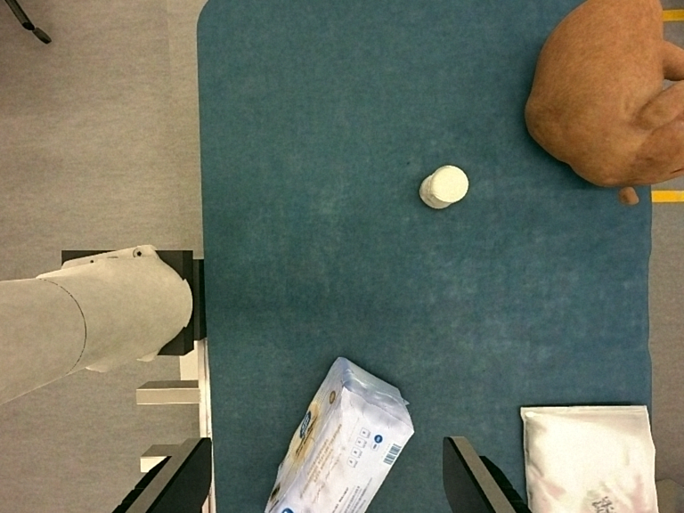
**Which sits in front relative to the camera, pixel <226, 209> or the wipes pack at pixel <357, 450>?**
The nearer one is the wipes pack at pixel <357, 450>.

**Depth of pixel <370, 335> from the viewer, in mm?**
About 388 mm from the camera.

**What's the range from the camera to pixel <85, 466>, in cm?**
Pixel <85, 466> sits about 120.2 cm away.

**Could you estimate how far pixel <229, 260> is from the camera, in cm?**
I'd say 39.4 cm.

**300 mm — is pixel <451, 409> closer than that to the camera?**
no

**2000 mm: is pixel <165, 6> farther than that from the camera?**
no

